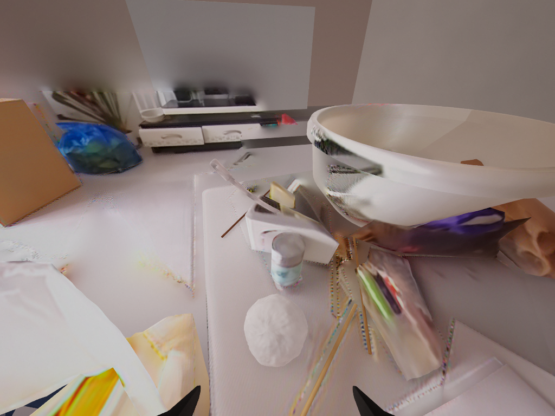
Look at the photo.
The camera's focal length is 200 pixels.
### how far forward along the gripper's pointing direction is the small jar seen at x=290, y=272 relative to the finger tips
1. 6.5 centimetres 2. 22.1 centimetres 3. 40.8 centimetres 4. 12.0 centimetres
4. 12.0 centimetres

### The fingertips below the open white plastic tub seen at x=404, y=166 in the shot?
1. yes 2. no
1. yes

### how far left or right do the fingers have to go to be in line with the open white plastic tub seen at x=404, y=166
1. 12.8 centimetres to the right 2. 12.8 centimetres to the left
1. 12.8 centimetres to the right

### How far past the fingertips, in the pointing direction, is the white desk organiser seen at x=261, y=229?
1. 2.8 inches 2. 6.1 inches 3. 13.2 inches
2. 6.1 inches

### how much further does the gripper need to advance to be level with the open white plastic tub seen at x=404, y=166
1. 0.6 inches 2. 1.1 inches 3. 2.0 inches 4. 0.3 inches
2. 1.1 inches

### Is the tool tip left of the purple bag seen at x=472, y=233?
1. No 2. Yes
2. Yes

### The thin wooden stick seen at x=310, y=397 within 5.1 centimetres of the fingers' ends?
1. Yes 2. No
2. No

